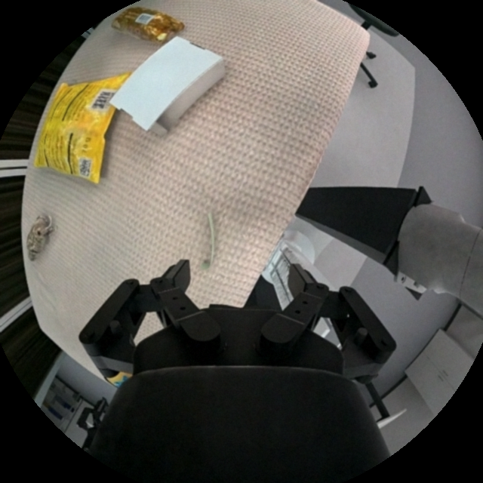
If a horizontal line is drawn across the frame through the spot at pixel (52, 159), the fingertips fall below it.
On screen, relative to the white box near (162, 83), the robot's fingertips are lower.
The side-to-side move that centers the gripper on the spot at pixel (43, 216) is 41.1 cm to the left.
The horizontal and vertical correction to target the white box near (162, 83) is 9.0 cm to the left and 20.5 cm up.
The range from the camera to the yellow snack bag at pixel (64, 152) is 14.5 cm.
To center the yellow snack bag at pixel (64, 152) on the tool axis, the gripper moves 25.2 cm to the left and 14.9 cm up.
